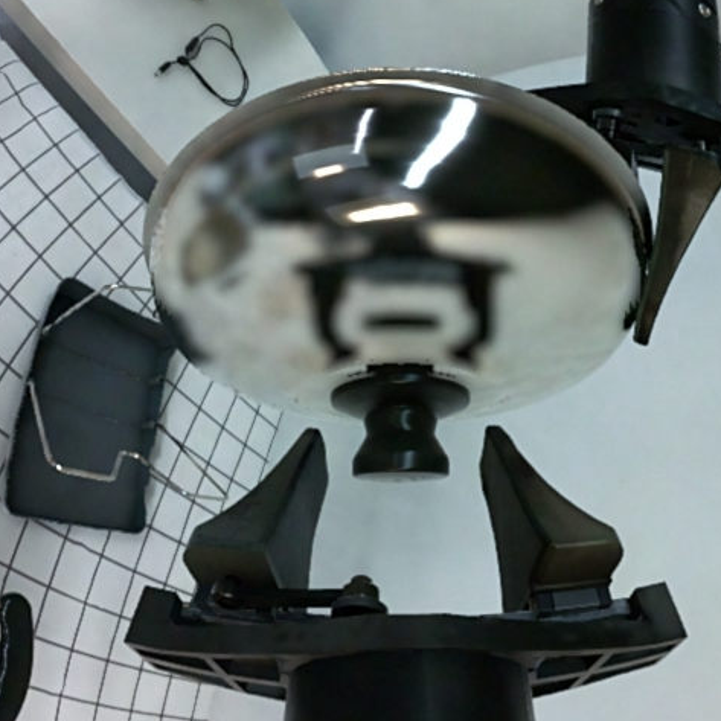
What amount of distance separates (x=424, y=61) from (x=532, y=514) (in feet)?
4.705

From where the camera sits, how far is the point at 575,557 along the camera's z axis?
83 millimetres

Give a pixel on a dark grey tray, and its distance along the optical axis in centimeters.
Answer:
(113, 357), 36.3 centimeters

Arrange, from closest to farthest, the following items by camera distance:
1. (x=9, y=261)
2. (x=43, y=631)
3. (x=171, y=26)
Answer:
(x=43, y=631), (x=9, y=261), (x=171, y=26)

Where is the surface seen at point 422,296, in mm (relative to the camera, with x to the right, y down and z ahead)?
(15, -16, 105)

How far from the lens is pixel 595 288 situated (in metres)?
0.105

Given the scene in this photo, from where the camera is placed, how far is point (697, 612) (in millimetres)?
204

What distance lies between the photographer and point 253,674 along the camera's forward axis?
0.081 meters

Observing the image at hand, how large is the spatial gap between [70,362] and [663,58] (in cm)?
43.8

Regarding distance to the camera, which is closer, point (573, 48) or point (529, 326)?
point (529, 326)

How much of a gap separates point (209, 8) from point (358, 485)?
0.771 meters

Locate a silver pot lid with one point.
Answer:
[323,235]

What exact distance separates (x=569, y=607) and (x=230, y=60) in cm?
77.6

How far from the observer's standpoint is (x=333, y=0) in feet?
3.283

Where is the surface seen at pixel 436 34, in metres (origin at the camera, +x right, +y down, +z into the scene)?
(0.206, -1.015, 1.036)

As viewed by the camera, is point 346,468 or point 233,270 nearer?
point 233,270

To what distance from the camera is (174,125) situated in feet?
1.501

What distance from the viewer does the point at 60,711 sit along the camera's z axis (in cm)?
21.2

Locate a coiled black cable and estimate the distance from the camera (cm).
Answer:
(185, 63), 45.9 cm

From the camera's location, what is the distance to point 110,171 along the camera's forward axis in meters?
0.375
